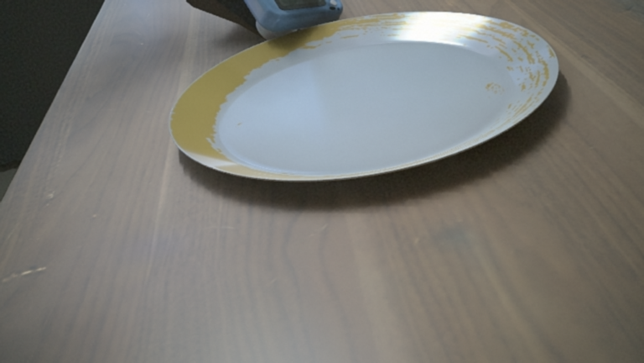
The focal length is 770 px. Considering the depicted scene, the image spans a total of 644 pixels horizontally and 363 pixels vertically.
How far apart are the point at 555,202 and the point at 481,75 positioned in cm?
16.4

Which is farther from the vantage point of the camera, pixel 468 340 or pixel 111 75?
pixel 111 75

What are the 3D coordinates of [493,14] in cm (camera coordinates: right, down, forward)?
(14.1, -13.7, 63.0)

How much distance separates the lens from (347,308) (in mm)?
343

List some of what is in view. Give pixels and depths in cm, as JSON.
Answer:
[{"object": "plate", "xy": [360, 119], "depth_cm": 49.9}]

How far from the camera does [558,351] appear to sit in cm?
29.8

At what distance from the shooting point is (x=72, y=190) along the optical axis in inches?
19.29

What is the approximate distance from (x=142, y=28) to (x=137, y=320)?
47.4cm

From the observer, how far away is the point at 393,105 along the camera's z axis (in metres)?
0.509

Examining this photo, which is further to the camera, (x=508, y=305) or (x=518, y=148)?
(x=518, y=148)

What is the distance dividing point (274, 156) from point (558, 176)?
0.558 feet

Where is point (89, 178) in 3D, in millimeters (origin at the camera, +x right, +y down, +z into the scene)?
(-152, -2, 500)

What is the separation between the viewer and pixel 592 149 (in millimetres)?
423

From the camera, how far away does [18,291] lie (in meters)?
0.400

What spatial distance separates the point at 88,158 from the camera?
0.527 m

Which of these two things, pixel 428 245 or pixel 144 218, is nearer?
pixel 428 245

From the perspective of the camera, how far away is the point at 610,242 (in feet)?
1.149

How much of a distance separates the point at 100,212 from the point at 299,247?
0.461 ft
